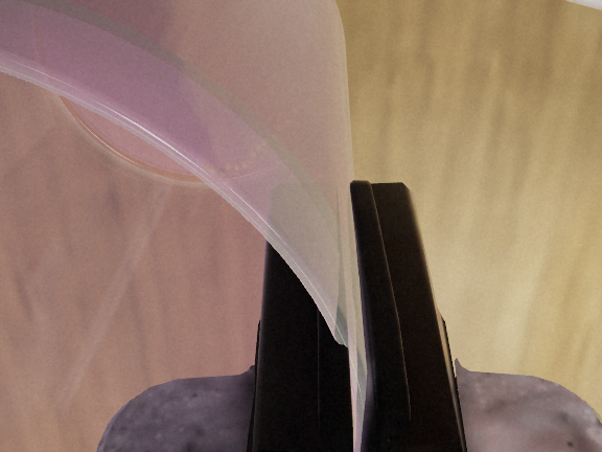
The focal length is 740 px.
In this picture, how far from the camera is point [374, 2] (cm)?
14.3 cm
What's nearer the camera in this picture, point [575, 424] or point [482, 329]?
point [575, 424]
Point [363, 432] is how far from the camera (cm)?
6.3 cm
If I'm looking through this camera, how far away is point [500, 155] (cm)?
16.0 cm
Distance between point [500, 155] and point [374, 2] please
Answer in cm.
4.4 cm
